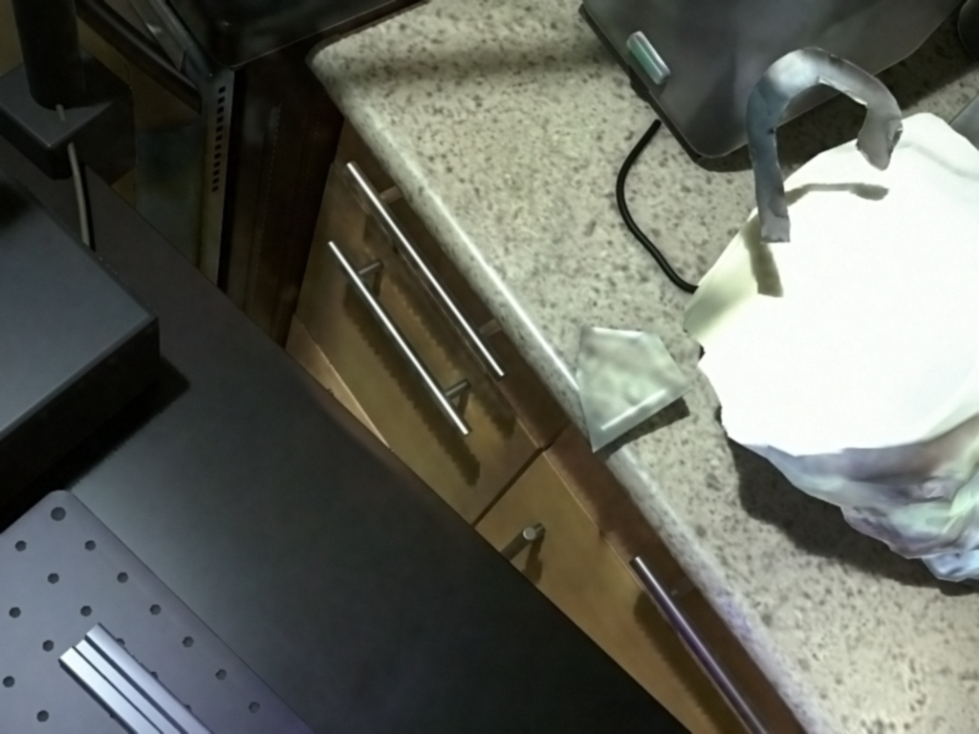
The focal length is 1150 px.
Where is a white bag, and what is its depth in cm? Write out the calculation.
Position in the image: (844, 310)
Opposite edges: (830, 53), (830, 502)
Span in the image = 502 − 53 = 449 px
Actual span ≈ 24.4 cm
Distance from the camera = focal length × actual span ÷ span in the image = 1150 × 24.4 ÷ 449 = 62.5 cm
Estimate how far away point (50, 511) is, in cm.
63.8
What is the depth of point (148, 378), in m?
0.678
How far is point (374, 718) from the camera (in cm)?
65.0
